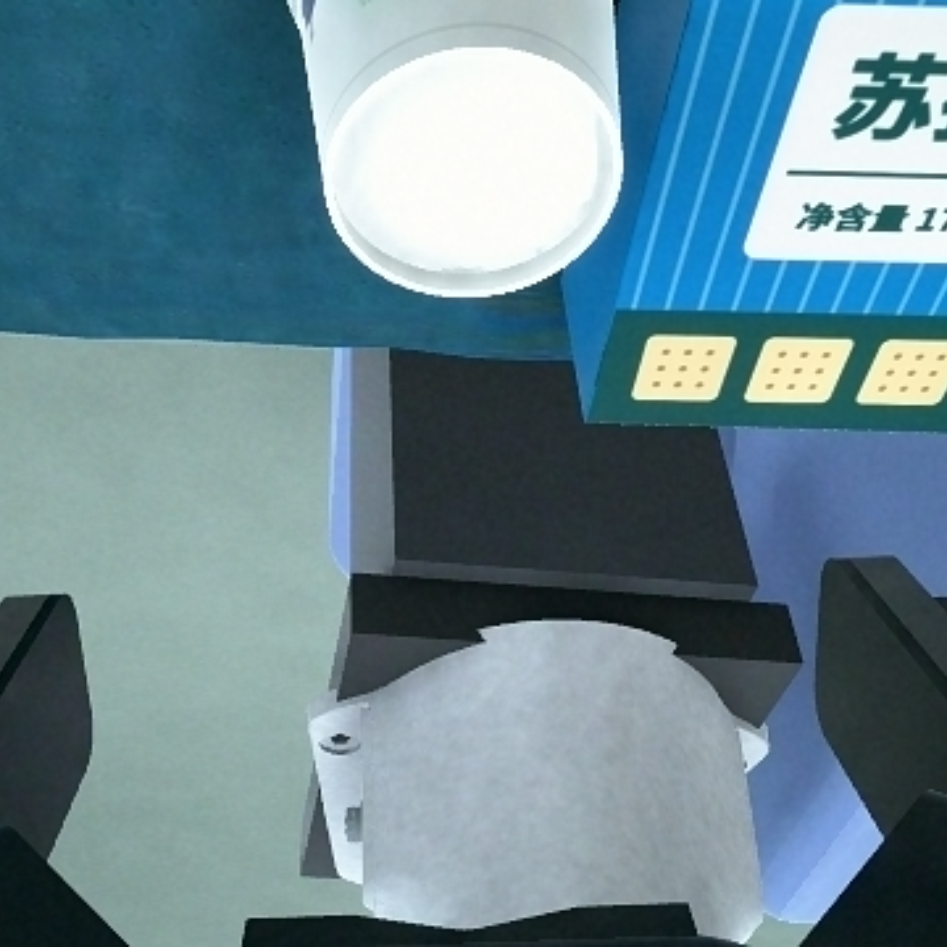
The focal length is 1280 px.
fingertips to the point at (658, 324) under 70mm?
=> no
fingertips to the point at (724, 309) under 71mm?
=> no
fingertips to the point at (695, 627) under 670mm?
=> yes
